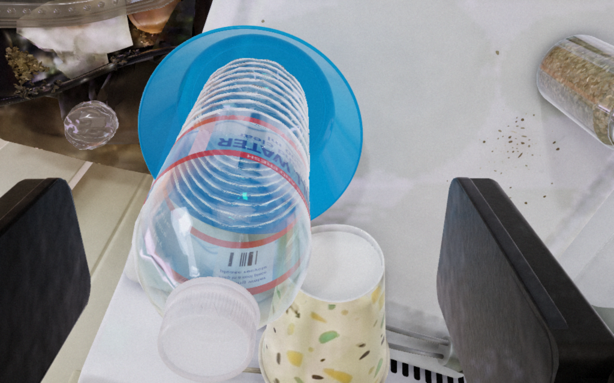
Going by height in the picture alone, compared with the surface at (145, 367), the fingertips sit higher.
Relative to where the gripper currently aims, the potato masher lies 11 cm right and 24 cm down.
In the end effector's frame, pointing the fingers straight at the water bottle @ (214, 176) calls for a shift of 2 cm left and 3 cm down.
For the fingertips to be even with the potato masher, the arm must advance 23 cm.
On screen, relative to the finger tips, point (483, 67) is higher.
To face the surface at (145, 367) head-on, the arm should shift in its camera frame down.
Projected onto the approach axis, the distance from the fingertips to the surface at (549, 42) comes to 24 cm.
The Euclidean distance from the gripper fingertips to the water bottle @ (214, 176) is 9 cm.
